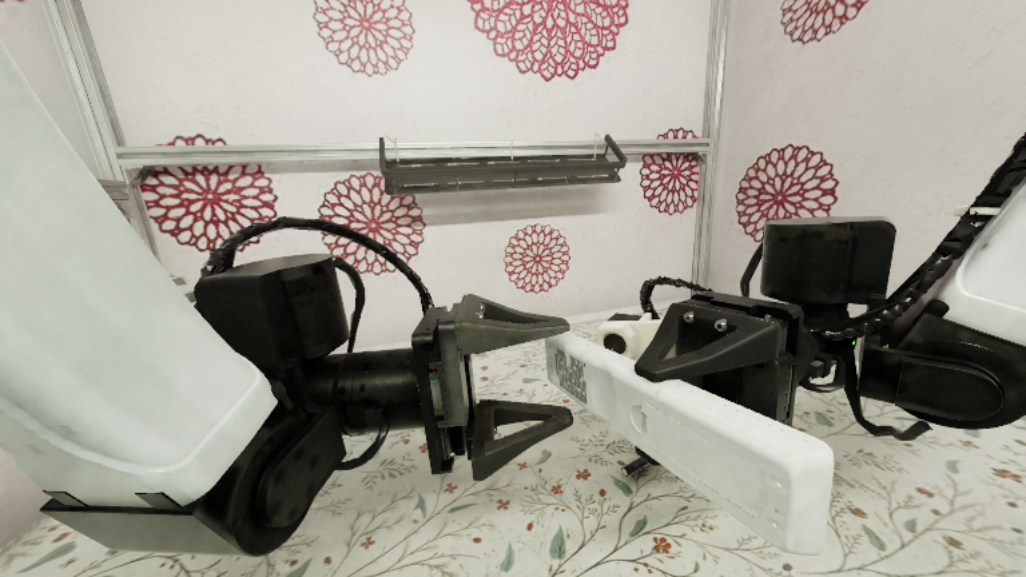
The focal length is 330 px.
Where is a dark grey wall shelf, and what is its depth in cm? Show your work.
Position in the image: (480, 170)
Edge pixels: (379, 166), (626, 162)
Size in pixels = √((626 - 379)² + (166 - 162)²) = 247 px
Actual size ≈ 48.9 cm
Distance from the camera = focal length · actual size / size in pixels = 330 · 48.9 / 247 = 65.3 cm
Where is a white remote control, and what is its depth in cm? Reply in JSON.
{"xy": [607, 379], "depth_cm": 21.4}
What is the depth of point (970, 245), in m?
0.201
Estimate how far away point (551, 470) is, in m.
0.377
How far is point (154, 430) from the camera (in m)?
0.116
